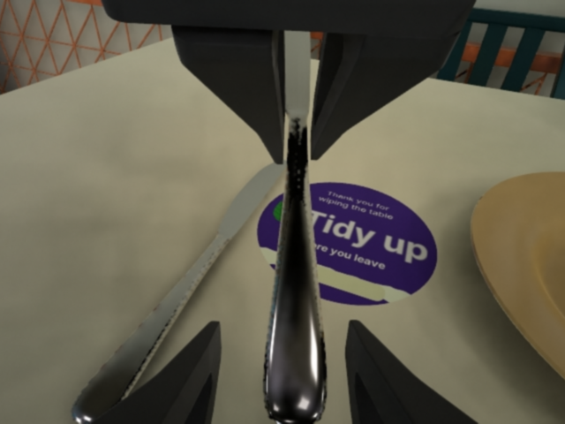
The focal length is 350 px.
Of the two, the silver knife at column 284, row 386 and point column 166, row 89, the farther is point column 166, row 89.
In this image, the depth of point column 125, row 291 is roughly 19.4 cm.
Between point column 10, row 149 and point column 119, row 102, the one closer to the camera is point column 10, row 149.
